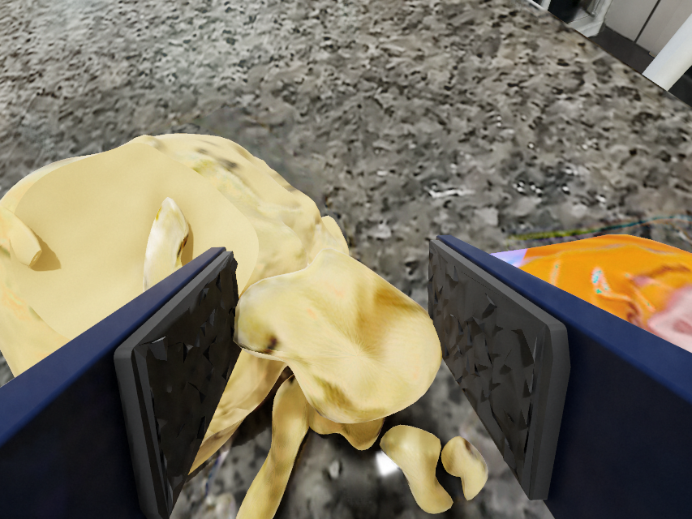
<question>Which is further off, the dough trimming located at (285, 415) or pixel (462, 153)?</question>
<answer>pixel (462, 153)</answer>
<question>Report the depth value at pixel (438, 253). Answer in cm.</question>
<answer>8.4 cm</answer>
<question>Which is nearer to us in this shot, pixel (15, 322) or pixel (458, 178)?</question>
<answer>pixel (15, 322)</answer>
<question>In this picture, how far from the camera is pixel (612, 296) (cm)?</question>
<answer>15.6 cm</answer>
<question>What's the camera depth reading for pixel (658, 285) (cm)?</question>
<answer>15.2 cm</answer>
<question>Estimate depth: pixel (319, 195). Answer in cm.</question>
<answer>22.5 cm</answer>
